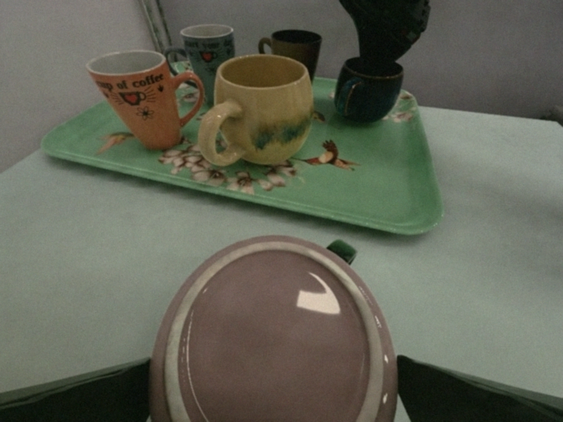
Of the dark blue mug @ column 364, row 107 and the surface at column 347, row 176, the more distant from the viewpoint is the dark blue mug @ column 364, row 107.
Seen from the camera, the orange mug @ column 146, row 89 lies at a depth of 20.6 cm.
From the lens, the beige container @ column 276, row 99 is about 18.0 cm away.
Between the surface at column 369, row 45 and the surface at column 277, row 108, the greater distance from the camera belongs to the surface at column 369, row 45.
